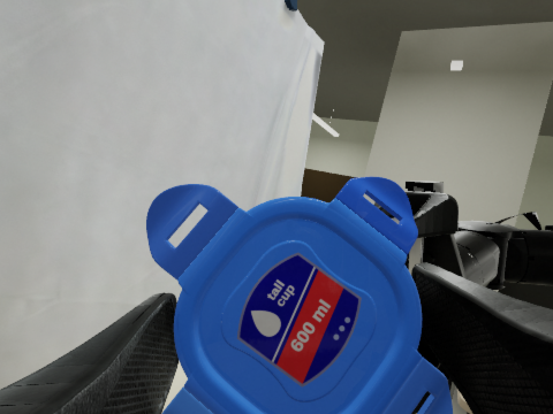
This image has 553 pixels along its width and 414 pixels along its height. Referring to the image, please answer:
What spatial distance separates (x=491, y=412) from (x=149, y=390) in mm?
92

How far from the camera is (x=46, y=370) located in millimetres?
72

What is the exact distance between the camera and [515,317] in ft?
0.227

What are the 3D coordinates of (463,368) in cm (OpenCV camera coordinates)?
(5.5, 4.7, 8.8)

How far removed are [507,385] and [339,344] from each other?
0.164 ft

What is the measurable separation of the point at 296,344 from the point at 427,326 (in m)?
0.046

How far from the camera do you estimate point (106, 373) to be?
0.072 metres

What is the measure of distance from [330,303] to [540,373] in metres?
0.061

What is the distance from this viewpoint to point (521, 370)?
0.066 m

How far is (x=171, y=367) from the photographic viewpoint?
10.7 cm

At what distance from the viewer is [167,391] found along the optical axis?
0.102m

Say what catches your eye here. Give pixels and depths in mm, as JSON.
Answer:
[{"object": "blue lid", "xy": [259, 308], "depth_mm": 111}]

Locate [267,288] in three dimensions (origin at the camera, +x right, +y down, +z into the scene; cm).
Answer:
(-0.3, 2.9, 11.2)

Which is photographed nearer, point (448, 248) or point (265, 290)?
point (265, 290)

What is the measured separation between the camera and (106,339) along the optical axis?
0.085 meters

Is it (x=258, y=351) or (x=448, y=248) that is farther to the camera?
(x=448, y=248)

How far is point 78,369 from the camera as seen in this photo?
72mm

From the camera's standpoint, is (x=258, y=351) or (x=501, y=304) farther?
(x=258, y=351)
